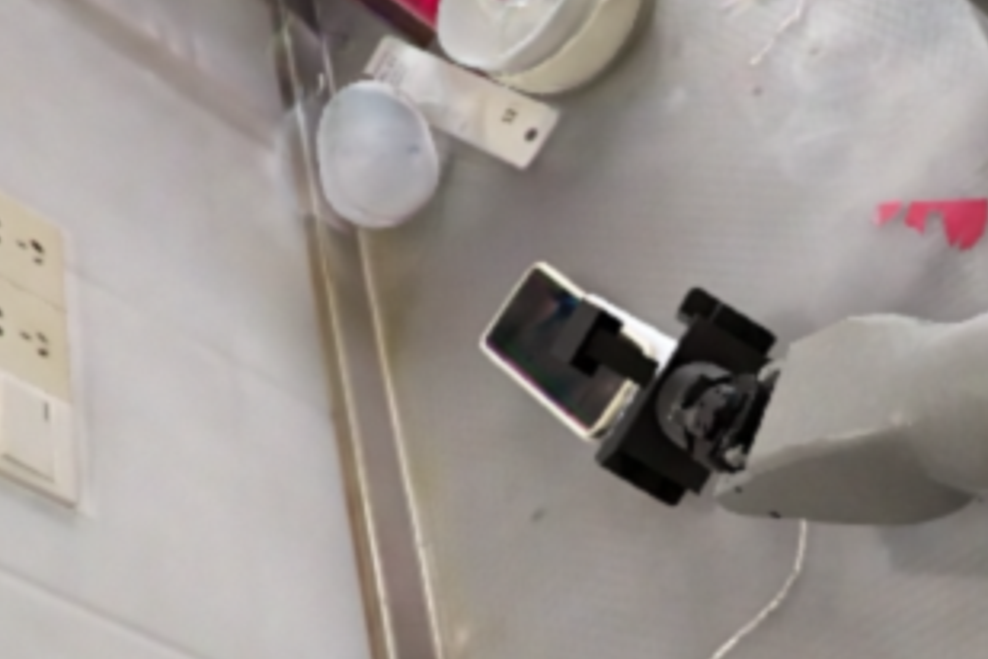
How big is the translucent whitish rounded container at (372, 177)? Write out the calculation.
Actual size ≈ 12.7 cm
Edge pixels: (377, 80), (377, 227)
Size in pixels = 227 - 80 = 147 px
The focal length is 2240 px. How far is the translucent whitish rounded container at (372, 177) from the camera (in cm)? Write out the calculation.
Depth = focal length * actual size / size in pixels = 2240 * 12.7 / 147 = 193.5 cm
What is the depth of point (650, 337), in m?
1.59
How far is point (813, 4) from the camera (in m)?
1.67
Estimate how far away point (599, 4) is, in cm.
175.0
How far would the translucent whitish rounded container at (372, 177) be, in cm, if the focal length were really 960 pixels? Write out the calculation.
Depth = focal length * actual size / size in pixels = 960 * 12.7 / 147 = 82.9 cm
